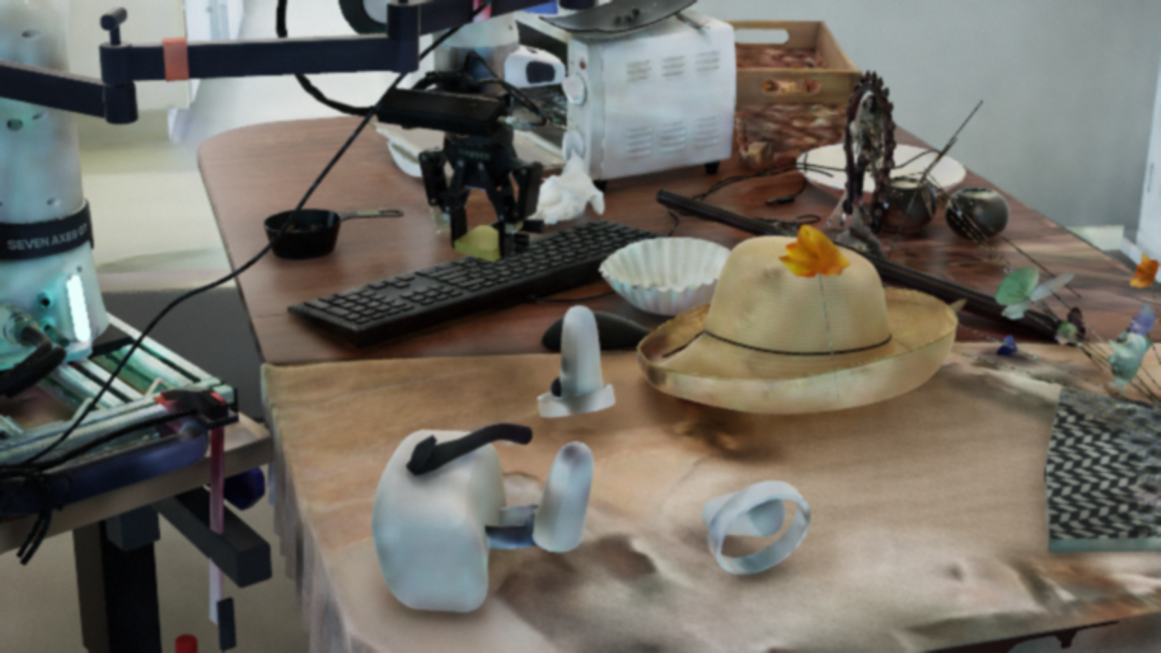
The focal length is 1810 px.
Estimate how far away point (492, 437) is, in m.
1.472
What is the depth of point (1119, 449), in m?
1.652
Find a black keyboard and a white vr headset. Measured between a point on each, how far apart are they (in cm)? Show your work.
Black keyboard: at (401, 313), depth ≈ 192.5 cm
White vr headset: at (428, 572), depth ≈ 138.4 cm
Difference across the image ≈ 21.5 cm
Depth difference = 192.5 - 138.4 = 54.1 cm
Straight-line distance = √(difference across the image² + depth difference²) = √(21.5² + 54.1²) = 58.2 cm
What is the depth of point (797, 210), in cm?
231.4
